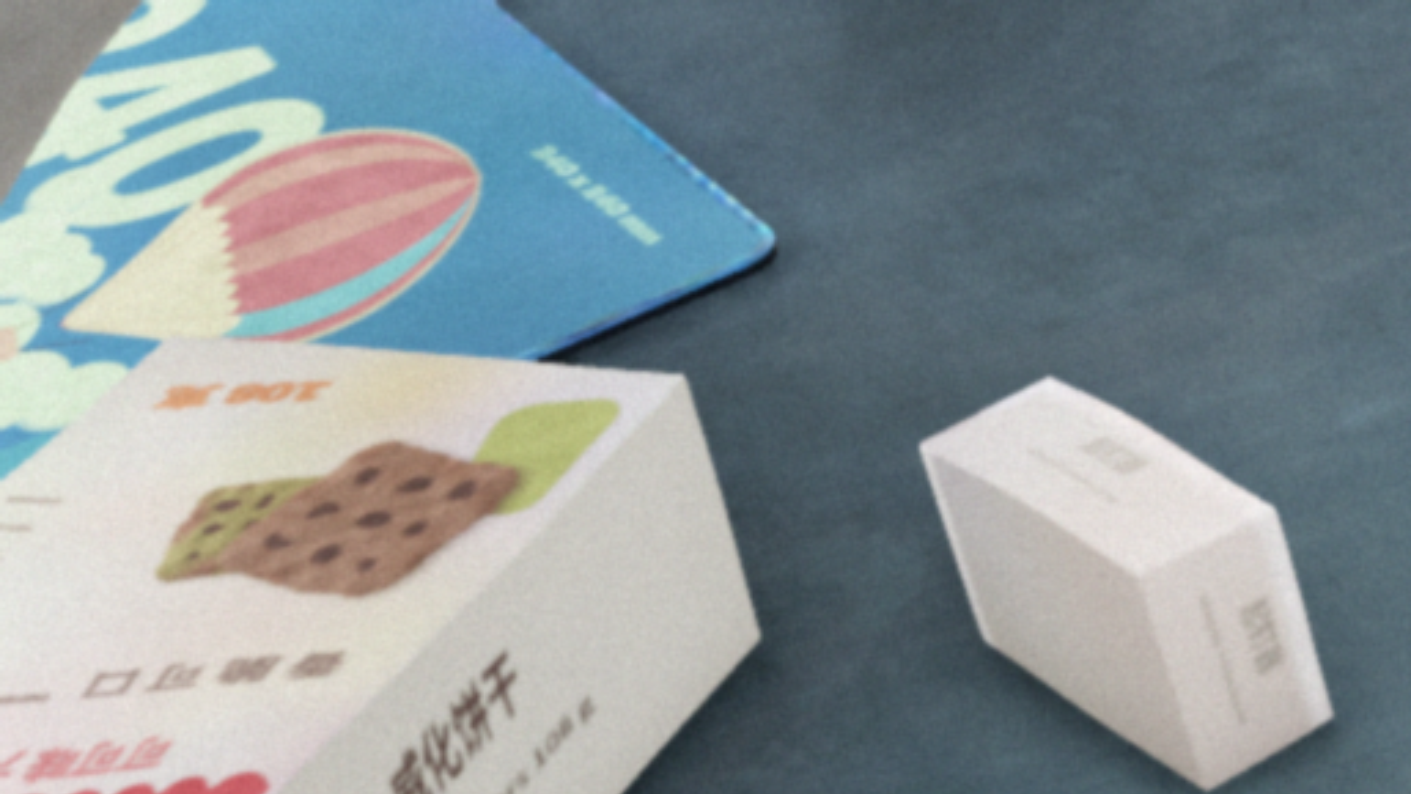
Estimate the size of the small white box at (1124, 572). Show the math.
Physical span ≈ 7.3 cm
Opposite edges: (925, 439), (1333, 712)
Span in pixels = sqrt((1333 - 925)^2 + (712 - 439)^2) = 491 px
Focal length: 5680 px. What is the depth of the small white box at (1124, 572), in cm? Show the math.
Distance = focal length * physical span / span in pixels = 5680 * 7.3 / 491 = 84.4 cm
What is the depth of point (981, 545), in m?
0.833
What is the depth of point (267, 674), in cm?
79.9
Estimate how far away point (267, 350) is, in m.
0.885
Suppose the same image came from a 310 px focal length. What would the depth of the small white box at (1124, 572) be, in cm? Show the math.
Distance = focal length * physical span / span in pixels = 310 * 7.3 / 491 = 4.6 cm
